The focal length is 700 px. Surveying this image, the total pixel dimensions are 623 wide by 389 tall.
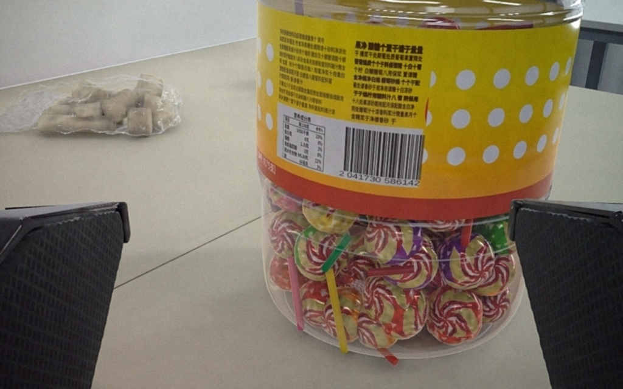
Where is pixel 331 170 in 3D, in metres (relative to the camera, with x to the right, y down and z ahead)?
(0.008, -0.010, 0.291)

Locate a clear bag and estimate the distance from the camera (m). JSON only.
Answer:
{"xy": [98, 102], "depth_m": 0.603}

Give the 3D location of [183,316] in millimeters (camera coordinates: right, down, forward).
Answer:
(-66, 63, 360)

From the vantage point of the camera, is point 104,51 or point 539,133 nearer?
point 539,133

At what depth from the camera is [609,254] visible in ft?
0.21

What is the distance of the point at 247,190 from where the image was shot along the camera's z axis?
0.51 meters

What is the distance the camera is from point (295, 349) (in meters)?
0.34

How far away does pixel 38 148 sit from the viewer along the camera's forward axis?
58.0 centimetres

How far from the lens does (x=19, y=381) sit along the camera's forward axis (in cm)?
6.1

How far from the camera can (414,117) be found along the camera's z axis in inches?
10.69

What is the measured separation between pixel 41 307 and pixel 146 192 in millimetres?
447

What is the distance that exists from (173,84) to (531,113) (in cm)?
56.0

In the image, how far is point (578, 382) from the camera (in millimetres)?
72

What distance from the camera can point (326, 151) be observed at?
0.29 meters

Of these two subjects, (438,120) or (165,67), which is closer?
(438,120)

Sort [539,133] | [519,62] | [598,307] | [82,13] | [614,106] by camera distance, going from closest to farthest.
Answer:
[598,307] → [519,62] → [539,133] → [614,106] → [82,13]

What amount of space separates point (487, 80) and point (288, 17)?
0.08 meters

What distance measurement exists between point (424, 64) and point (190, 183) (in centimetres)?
29.3
